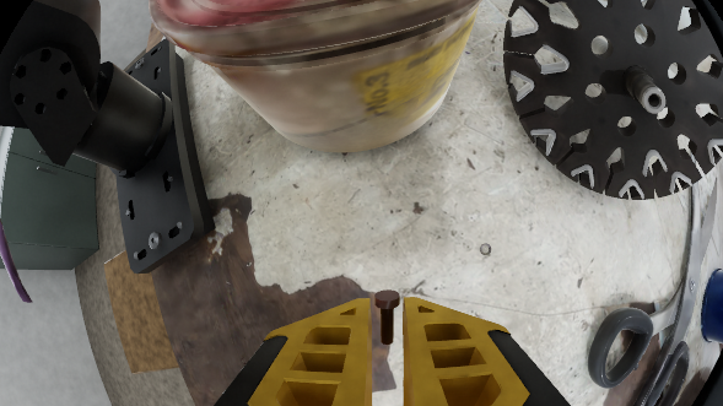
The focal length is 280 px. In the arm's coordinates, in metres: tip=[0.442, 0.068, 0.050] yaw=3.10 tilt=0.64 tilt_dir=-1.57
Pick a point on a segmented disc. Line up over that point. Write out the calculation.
Segmented disc: at (631, 85)
Where the gripper would land: (389, 287)
Gap right in the picture ≈ 0.124 m
Gap up in the picture ≈ 0.094 m
Picture right, in the arm's axes = (cos(yaw), sin(yaw)) = (cos(3.10), sin(3.10)) = (-0.999, 0.042)
Picture up, in the arm's axes = (-sin(yaw), cos(yaw)) = (-0.042, -0.999)
Move = gap right × picture right + gap up × picture up = 0.124 × (-0.999, 0.042) + 0.094 × (-0.042, -0.999) = (-0.128, -0.089) m
Goal = tip + move = (0.442, 0.068) + (-0.128, -0.089) = (0.314, -0.021) m
Distance to move = √((-0.128)² + (-0.089)²) = 0.156 m
Lined up to begin with (within 0.02 m)? 0.156 ≥ 0.02, so no
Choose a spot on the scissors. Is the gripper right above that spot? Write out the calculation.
Scissors: at (685, 299)
Where the gripper would land: (389, 287)
Gap right in the picture ≈ 0.256 m
Gap up in the picture ≈ -0.030 m
Picture right, in the arm's axes = (cos(yaw), sin(yaw)) = (cos(3.10), sin(3.10)) = (-0.999, 0.042)
Picture up, in the arm's axes = (-sin(yaw), cos(yaw)) = (-0.042, -0.999)
Move = gap right × picture right + gap up × picture up = 0.256 × (-0.999, 0.042) + (-0.030) × (-0.042, -0.999) = (-0.254, 0.041) m
Goal = tip + move = (0.442, 0.068) + (-0.254, 0.041) = (0.188, 0.109) m
Distance to move = √((-0.254)² + 0.041²) = 0.257 m
Lined up (within 0.02 m)? 0.257 ≥ 0.02, so no
